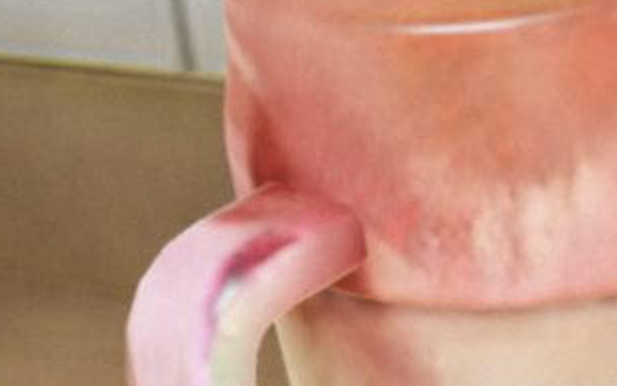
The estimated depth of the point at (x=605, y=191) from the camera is twenty-five centimetres.
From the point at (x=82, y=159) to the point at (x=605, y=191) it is twenty-one centimetres.
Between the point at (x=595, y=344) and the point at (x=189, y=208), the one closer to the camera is the point at (x=595, y=344).
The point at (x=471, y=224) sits twenty-five centimetres from the camera.
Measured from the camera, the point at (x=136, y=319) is twenty-six centimetres away.
